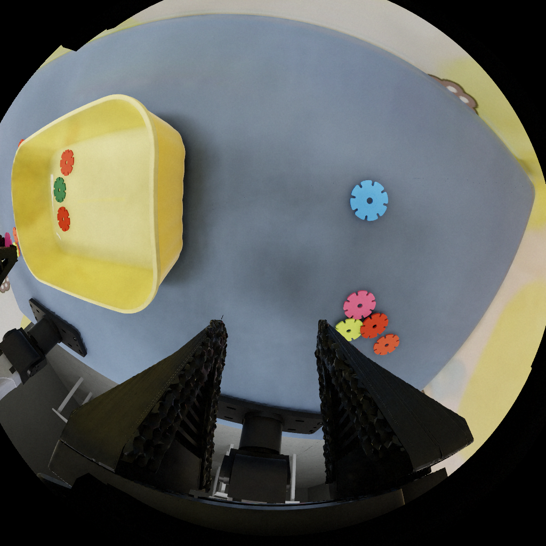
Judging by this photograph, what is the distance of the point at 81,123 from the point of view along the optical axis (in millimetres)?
94

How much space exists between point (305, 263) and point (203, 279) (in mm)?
97

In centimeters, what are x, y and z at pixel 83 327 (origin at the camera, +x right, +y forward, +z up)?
(-32.9, 26.3, -9.4)

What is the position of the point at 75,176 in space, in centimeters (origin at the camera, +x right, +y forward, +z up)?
(-22.5, 15.2, 11.0)

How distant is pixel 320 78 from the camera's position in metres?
0.115

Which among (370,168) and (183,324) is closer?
(370,168)

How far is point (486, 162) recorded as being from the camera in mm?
118

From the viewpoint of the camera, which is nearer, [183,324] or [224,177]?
[224,177]

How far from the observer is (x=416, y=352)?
22.4cm

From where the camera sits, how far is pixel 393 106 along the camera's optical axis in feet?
0.384

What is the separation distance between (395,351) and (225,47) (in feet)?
1.189

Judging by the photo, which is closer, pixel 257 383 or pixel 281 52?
pixel 281 52

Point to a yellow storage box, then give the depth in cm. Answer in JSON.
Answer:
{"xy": [115, 146], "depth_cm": 14.1}

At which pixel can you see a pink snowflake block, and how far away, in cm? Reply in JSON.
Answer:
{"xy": [368, 301], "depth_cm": 19.2}

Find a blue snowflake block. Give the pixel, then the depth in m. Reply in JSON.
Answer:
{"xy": [363, 196], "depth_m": 0.152}

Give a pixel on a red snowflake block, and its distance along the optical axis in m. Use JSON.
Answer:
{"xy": [366, 333], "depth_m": 0.206}

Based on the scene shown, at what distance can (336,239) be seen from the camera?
17.2cm

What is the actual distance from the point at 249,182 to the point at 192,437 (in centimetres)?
16.6

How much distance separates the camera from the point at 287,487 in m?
0.170

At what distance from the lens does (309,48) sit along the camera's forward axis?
0.102 m

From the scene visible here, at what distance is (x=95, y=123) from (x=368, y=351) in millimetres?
360
